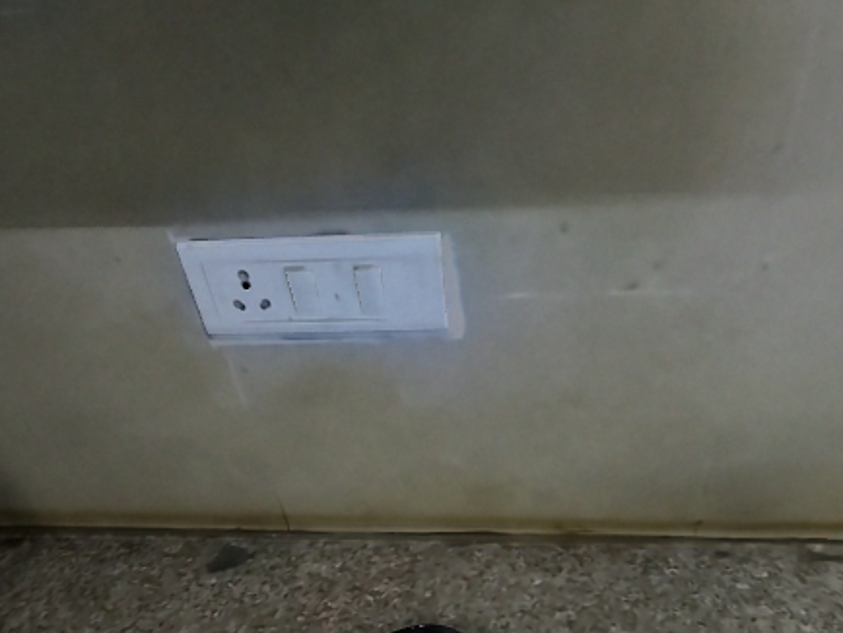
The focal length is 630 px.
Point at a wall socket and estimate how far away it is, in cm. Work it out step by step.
Pixel: (274, 294)
Endpoints: (192, 290), (444, 279)
Size in pixels = sqrt((444 - 192)^2 + (290 - 279)^2) = 252 px
Actual size ≈ 21.3 cm
Distance from the camera = focal length * actual size / size in pixels = 630 * 21.3 / 252 = 53.2 cm
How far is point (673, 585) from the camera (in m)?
0.631
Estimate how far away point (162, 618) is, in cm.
64.7
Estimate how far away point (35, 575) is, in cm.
70.6
